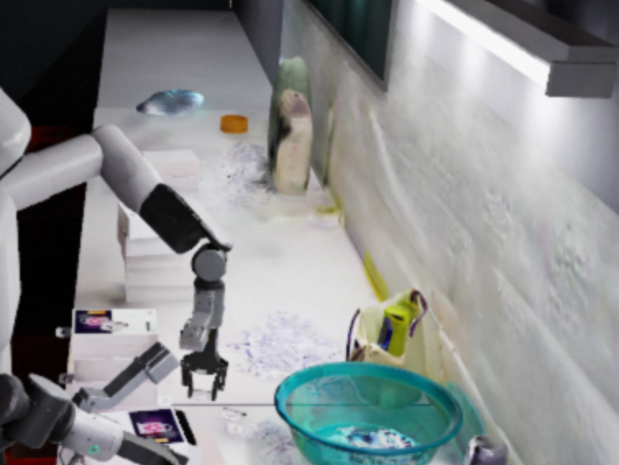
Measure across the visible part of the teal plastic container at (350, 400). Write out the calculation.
Real size ≈ 31.5 cm
Edges: (287, 423), (463, 423)
Size in pixels = 463 - 287 = 176 px
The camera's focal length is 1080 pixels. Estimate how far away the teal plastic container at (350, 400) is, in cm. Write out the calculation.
Distance from the camera = focal length * real size / size in pixels = 1080 * 31.5 / 176 = 193.3 cm
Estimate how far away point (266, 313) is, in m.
2.60
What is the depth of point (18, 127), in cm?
164.7
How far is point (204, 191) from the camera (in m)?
3.42
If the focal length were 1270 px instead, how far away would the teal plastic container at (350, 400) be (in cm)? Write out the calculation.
Distance from the camera = focal length * real size / size in pixels = 1270 * 31.5 / 176 = 227.3 cm
